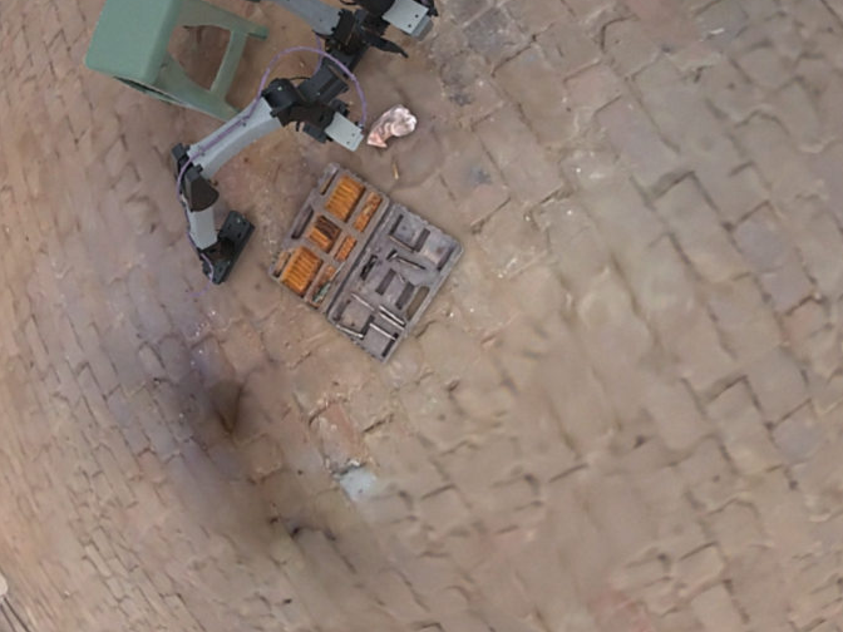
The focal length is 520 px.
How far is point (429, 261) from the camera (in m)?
1.17
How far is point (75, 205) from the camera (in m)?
1.58
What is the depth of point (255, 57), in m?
1.30
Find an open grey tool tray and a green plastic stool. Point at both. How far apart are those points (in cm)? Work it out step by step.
Open grey tool tray: pixel (310, 272), depth ≈ 126.9 cm
Green plastic stool: pixel (141, 55), depth ≈ 98.9 cm
Gap across the image ≈ 61.9 cm
Depth gap = 126.9 - 98.9 = 28.0 cm
Straight-line distance = sqrt(gap across the image^2 + depth gap^2) = sqrt(61.9^2 + 28.0^2) = 67.9 cm
